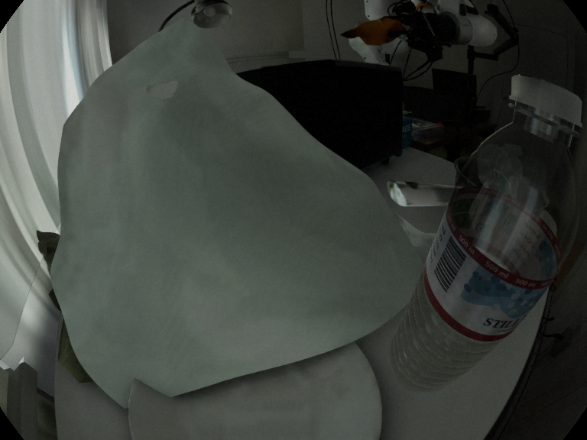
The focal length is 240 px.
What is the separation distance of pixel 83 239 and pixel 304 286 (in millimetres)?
161

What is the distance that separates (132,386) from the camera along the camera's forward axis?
0.12 metres

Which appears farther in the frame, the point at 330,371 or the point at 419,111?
the point at 419,111

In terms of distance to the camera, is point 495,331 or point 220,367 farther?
point 220,367

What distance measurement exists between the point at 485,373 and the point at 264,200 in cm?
22.5

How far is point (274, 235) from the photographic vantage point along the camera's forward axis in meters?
0.14

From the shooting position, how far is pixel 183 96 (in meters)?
0.14

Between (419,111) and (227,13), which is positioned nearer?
(227,13)

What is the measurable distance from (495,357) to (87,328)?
1.110 ft

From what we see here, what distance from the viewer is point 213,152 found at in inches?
5.58

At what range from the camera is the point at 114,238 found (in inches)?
4.92

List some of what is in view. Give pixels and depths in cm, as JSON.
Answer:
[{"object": "large pale sheet", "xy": [162, 285], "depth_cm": 12.9}, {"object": "orange snack bag", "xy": [374, 30], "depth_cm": 35.8}, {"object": "water bottle", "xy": [457, 287], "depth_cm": 7.8}, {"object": "lamp", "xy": [217, 10], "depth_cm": 77.1}]

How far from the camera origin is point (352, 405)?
11.9 cm

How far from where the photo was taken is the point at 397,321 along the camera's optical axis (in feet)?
0.60

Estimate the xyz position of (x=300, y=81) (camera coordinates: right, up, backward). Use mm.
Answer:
(11, 213, -326)

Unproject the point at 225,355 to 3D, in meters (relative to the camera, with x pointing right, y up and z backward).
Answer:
(-0.046, -0.091, -0.139)

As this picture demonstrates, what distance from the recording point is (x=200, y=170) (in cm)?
13.5

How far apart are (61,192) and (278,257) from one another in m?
0.18
